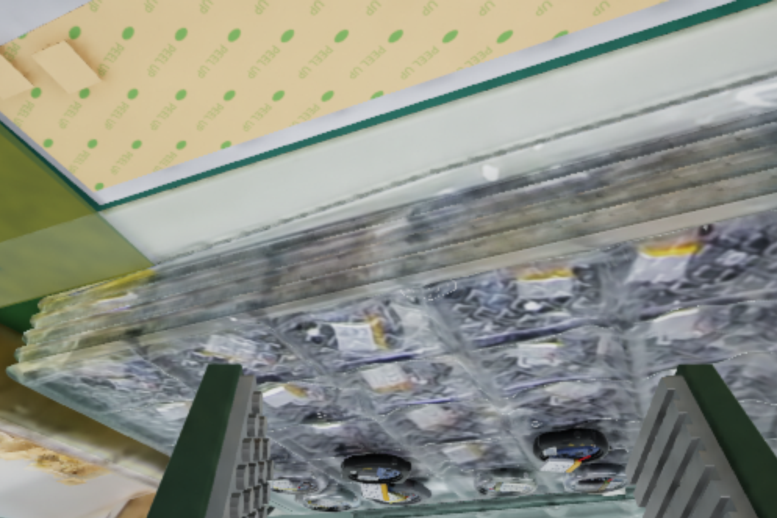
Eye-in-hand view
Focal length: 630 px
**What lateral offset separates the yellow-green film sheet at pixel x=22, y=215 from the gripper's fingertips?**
Looks like 6.7in to the left.

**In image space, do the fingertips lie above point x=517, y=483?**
Yes.

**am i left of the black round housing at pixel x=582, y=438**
yes

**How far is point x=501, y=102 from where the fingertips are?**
6.1in in a straight line.

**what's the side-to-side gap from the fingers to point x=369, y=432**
Estimate: 0.7in to the left.

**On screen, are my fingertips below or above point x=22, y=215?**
In the photo, the fingertips are below point x=22, y=215.

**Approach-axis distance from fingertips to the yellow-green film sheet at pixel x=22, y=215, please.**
6.9in in the pointing direction.

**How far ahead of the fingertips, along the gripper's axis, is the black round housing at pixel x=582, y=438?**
Estimated 6.6in.

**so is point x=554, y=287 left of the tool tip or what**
no

